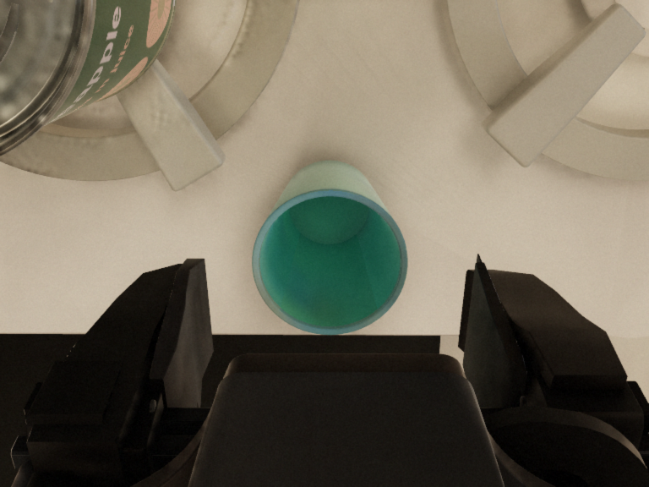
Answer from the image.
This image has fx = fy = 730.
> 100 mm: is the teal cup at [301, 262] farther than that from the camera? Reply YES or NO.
YES.
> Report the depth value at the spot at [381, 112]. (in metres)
0.230 m from the camera.
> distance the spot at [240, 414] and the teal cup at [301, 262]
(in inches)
~6.0 in
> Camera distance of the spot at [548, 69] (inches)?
It's 7.9 in away.
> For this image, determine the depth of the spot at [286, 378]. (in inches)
I'd say 3.0 in.
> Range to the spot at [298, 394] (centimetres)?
Roughly 7.4 cm.
